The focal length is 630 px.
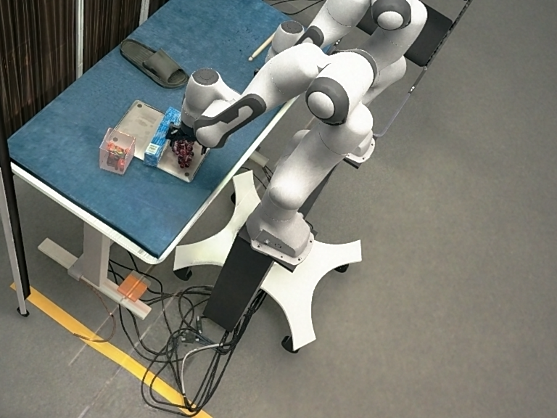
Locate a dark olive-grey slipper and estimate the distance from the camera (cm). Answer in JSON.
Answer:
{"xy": [163, 74], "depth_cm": 217.1}

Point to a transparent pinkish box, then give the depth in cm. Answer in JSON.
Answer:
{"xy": [112, 144], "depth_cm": 188.1}

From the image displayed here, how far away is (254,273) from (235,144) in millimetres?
441

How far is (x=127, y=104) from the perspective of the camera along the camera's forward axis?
211.3 centimetres

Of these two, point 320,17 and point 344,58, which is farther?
point 320,17

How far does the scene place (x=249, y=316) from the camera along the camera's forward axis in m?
2.61

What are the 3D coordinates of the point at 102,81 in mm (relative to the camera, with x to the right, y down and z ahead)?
(-594, -430, 2136)

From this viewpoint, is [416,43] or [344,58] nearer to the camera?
[344,58]

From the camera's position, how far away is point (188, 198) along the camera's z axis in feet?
6.52

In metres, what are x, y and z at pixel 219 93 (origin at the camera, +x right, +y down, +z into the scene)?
(-0.158, -0.309, 1.688)

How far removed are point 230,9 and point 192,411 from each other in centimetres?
154.1

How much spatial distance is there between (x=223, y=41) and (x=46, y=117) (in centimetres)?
73.4

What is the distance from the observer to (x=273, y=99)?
1544mm

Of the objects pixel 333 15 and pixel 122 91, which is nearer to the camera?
pixel 333 15

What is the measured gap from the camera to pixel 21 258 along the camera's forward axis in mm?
2092

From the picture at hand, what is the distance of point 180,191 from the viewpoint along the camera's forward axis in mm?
1994

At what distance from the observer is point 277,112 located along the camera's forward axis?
2291 millimetres

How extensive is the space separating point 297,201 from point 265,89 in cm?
30.4

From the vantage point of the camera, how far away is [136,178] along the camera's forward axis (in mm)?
1975
